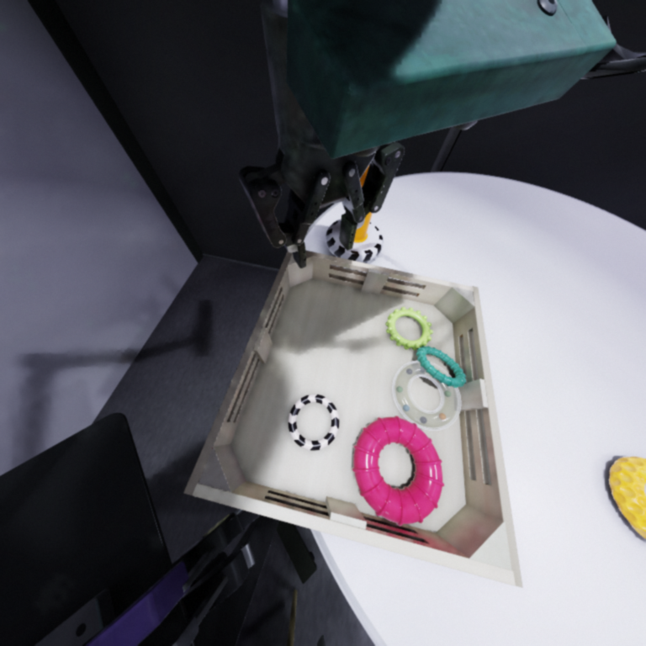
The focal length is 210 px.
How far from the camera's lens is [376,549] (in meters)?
0.207

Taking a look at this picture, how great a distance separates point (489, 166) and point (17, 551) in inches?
57.86

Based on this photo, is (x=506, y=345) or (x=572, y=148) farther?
(x=572, y=148)

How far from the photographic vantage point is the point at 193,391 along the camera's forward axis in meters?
1.264

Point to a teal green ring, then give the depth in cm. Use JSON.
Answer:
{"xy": [457, 383], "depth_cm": 25.0}

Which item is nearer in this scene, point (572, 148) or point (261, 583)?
point (572, 148)

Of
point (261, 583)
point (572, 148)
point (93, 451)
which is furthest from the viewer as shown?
point (261, 583)

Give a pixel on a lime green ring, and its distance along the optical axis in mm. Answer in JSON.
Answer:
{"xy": [420, 343], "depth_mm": 297}

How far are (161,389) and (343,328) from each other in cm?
142.8

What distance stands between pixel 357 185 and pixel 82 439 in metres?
0.390

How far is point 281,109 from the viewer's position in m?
0.126

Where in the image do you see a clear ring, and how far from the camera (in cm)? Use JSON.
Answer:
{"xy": [401, 384], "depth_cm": 25.8}

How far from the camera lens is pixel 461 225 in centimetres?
44.9

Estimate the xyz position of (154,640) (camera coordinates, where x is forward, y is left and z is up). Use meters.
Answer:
(0.173, 0.138, -0.260)

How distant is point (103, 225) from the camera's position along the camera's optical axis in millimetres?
1017

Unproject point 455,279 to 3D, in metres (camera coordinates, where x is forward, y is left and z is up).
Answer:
(0.377, -0.237, 0.078)

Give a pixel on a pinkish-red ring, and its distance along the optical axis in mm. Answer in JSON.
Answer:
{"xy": [420, 496], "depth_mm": 205}

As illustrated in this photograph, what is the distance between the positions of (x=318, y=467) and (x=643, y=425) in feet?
1.423

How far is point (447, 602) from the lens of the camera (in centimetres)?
19.4

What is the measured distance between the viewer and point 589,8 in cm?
8.6

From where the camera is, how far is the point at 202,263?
1.726m
